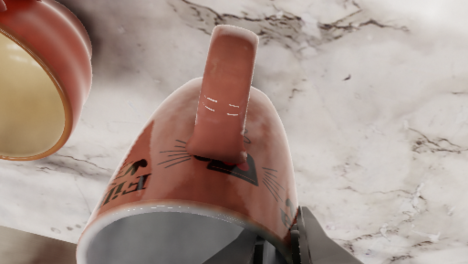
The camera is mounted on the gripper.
The approach depth from the fingertips to the small red cup at (2, 93) is about 6.5 cm.
Aligning the TCP with the small red cup at (2, 93) requires a shift to the left.
